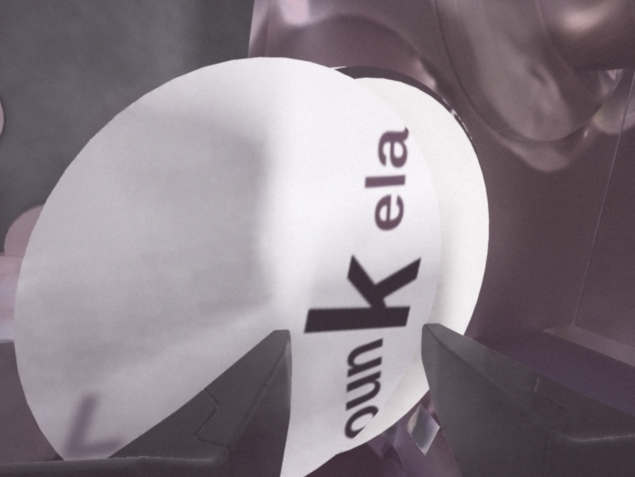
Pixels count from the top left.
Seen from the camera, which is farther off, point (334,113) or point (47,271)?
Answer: point (334,113)
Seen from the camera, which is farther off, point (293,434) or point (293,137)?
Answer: point (293,434)
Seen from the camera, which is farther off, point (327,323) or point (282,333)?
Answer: point (327,323)
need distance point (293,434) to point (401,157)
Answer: 0.101 meters
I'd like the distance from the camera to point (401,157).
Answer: 0.144 meters
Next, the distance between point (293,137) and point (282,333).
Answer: 0.054 meters
